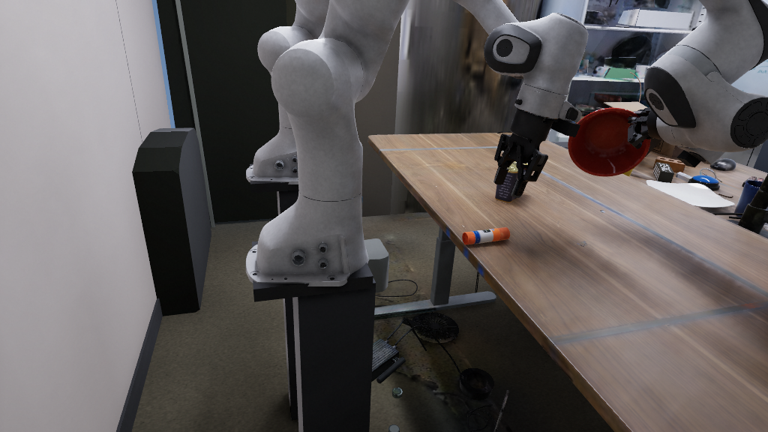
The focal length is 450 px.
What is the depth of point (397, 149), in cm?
161.2
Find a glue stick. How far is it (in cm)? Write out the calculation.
Pixel: (494, 235)
Edges: (462, 239), (500, 234)
Size in the image = √((500 - 462)² + (239 - 234)²) = 38 px
Actual size ≈ 8.3 cm
Depth = focal length · actual size / size in the image = 450 · 8.3 / 38 = 98.3 cm
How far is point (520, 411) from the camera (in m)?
1.649
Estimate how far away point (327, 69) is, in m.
0.591
